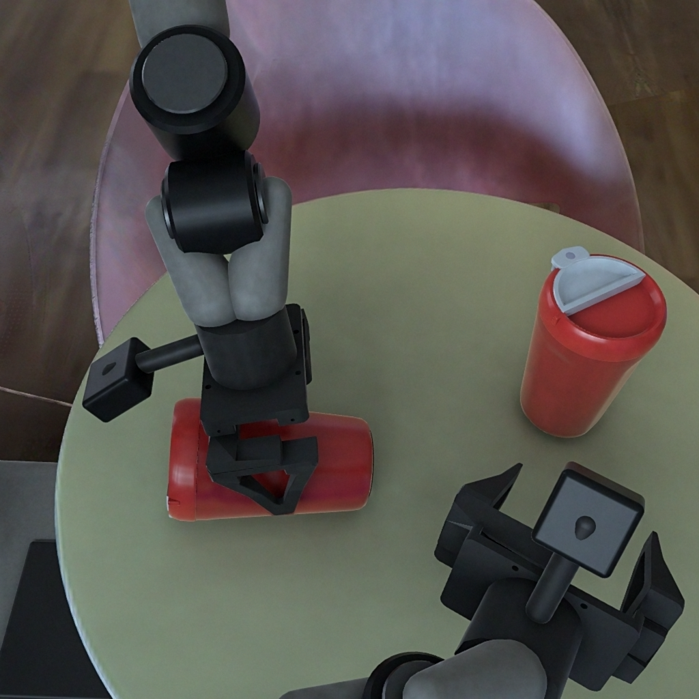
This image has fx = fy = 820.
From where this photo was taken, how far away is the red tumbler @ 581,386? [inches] 23.2
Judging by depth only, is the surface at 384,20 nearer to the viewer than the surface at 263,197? nope
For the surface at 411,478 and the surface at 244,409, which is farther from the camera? surface at 411,478
